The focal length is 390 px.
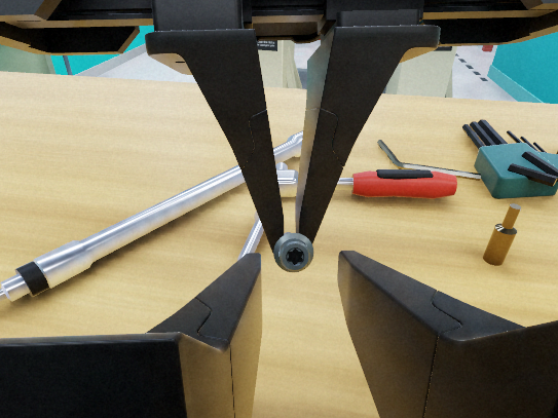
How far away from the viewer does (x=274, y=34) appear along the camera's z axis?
193mm

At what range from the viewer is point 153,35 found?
0.319ft

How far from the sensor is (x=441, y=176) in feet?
0.97

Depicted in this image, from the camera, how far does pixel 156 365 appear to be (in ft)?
0.11

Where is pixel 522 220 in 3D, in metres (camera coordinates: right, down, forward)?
(0.178, 0.008, 0.285)

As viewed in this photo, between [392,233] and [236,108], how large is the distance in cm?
19.0

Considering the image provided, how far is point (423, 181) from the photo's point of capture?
11.55 inches

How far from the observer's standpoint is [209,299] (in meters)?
0.07

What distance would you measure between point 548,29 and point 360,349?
0.12 m

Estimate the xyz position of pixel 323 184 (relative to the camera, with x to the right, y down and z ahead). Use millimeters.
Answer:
(14, -8, 122)

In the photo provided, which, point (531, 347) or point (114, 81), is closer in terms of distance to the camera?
point (531, 347)

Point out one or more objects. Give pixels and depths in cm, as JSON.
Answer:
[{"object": "teal allen key holder", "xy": [524, 161], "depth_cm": 32.2}, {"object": "red-handled ratchet", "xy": [434, 187], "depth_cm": 29.3}, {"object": "small brown socket", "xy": [493, 248], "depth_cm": 23.7}, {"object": "bolt", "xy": [293, 245], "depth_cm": 11.8}]

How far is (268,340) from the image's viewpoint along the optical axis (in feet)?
0.63

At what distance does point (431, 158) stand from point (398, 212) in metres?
0.11

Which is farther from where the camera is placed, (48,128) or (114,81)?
(114,81)

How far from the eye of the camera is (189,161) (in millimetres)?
362

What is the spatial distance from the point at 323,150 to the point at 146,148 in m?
0.31

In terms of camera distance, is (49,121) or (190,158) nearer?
(190,158)
